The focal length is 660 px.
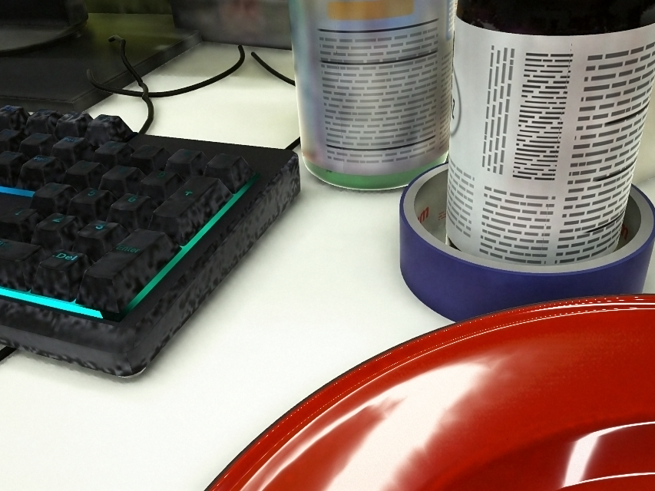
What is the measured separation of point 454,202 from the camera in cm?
22.4

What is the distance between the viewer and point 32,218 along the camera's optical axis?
24.2 cm

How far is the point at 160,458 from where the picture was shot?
0.181 metres

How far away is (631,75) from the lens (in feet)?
0.596

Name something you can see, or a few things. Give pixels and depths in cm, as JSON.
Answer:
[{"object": "black lit keyboard", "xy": [18, 230], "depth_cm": 23.7}]

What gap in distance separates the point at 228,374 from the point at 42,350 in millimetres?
62

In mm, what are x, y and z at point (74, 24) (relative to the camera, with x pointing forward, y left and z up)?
(557, 216, 189)

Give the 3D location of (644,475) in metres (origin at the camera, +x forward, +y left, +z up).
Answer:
(0.162, -0.077, -0.056)

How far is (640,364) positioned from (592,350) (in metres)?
0.012

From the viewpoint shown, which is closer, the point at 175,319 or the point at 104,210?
the point at 175,319

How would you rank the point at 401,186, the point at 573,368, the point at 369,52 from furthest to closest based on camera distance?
the point at 401,186
the point at 369,52
the point at 573,368

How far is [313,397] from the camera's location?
6.42 inches

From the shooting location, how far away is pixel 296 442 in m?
0.155

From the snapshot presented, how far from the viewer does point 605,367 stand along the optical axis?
0.177 meters

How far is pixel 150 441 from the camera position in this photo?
0.610ft

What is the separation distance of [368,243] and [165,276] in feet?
0.279

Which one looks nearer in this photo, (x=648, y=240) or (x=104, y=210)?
(x=648, y=240)

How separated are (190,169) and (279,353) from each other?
95mm
